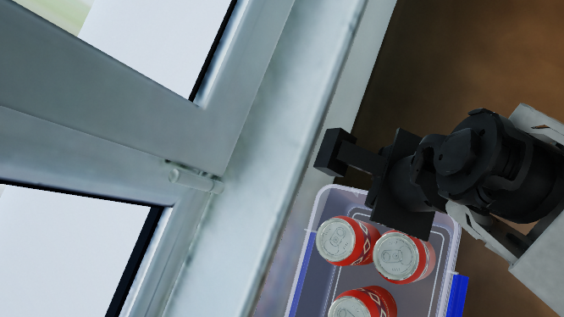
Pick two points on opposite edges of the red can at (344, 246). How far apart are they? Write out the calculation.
True size ≈ 6.2 cm
Edge pixels: (339, 265), (353, 218)
Size in pixels = √((353 - 339)² + (265 - 218)²) = 49 px
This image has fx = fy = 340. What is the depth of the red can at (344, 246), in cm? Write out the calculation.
Depth = focal length · true size / size in pixels = 340 · 6.2 / 49 = 43.0 cm
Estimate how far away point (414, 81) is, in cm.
58.5
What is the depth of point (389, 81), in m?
0.605
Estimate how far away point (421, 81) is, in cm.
58.0
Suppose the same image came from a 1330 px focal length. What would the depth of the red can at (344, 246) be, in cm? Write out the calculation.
Depth = focal length · true size / size in pixels = 1330 · 6.2 / 49 = 168.3 cm
